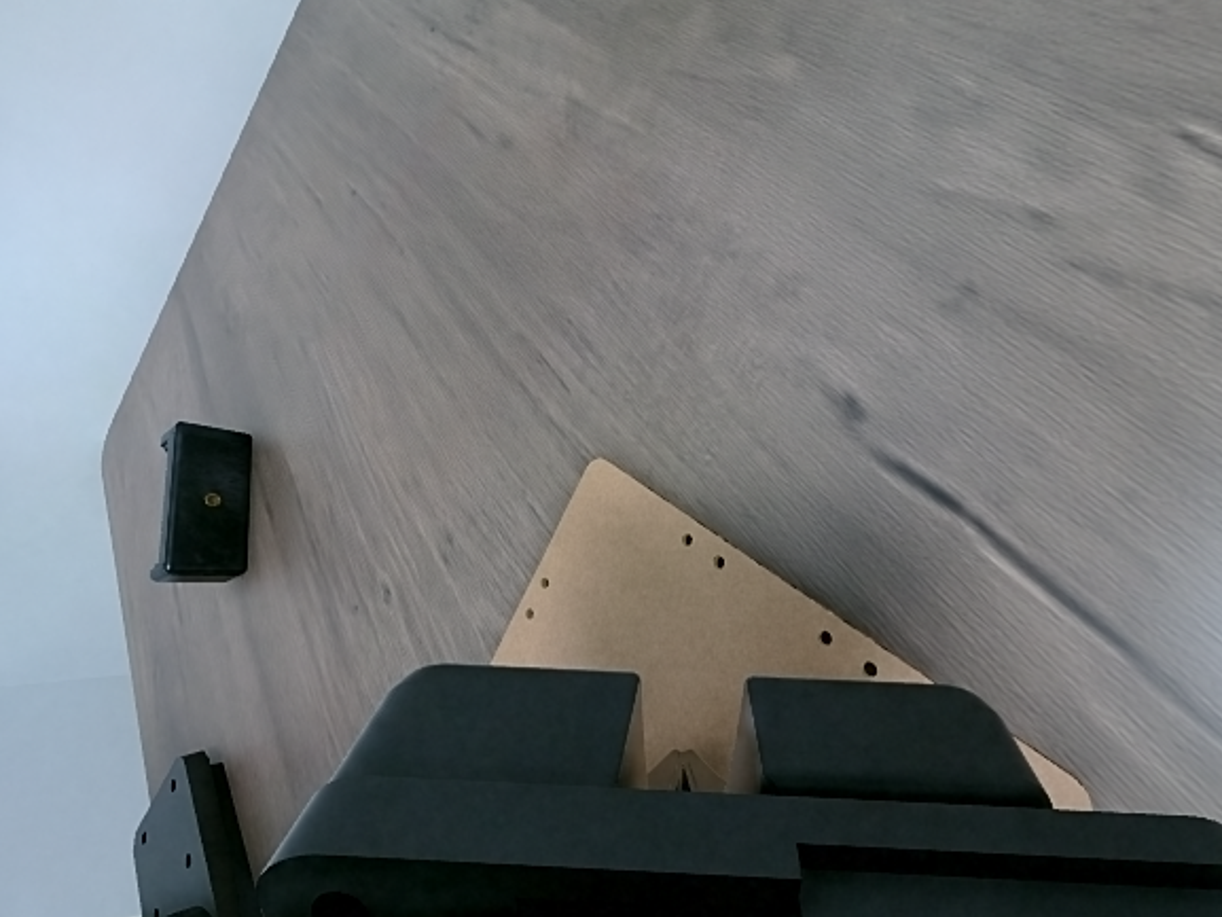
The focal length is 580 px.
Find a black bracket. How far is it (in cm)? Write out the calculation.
Pixel: (195, 519)
Edges: (197, 582), (206, 425)
Span in pixels = sqrt((206 - 197)^2 + (582 - 425)^2) = 157 px
Real span: about 8.4 cm
Depth = focal length * real span / span in pixels = 580 * 8.4 / 157 = 31.0 cm
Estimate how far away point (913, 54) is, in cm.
15.2
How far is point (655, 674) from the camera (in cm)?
16.2
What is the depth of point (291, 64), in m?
0.397
